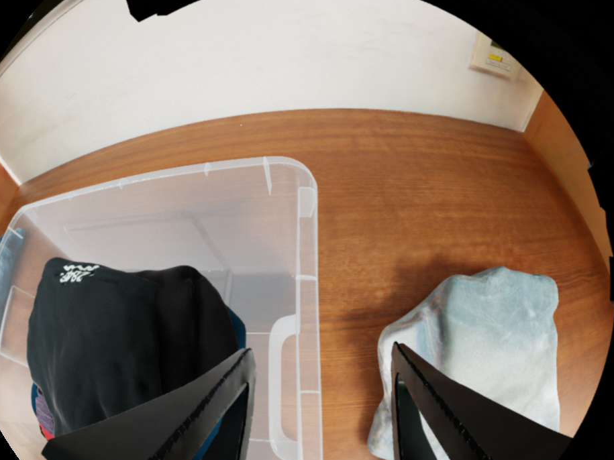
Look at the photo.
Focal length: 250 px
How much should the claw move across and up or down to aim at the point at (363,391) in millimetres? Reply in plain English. Move 42 mm to the right and 115 mm down.
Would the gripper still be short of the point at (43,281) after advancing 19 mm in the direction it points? Yes
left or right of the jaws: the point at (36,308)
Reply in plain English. Left for the point at (36,308).
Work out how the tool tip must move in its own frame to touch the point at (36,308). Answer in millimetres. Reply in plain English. In the end effector's frame, the offset from the fingertips to the point at (36,308) is 263 mm to the left, 23 mm down and 28 mm forward.
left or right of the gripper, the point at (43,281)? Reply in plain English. That's left.
